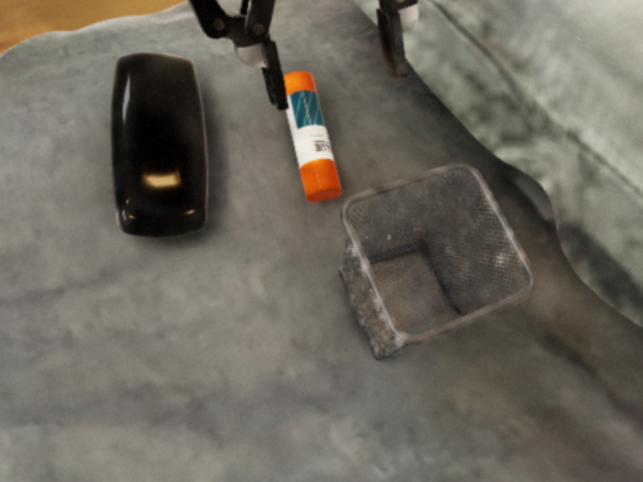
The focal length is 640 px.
| estimated 3D distance, the orange glue stick @ (307,123) to the mesh pen holder @ (412,300) | 157 millimeters. |
| estimated depth of the mesh pen holder @ (412,300) | 466 millimeters. |
| depth of the black case @ (152,104) | 484 millimeters. |
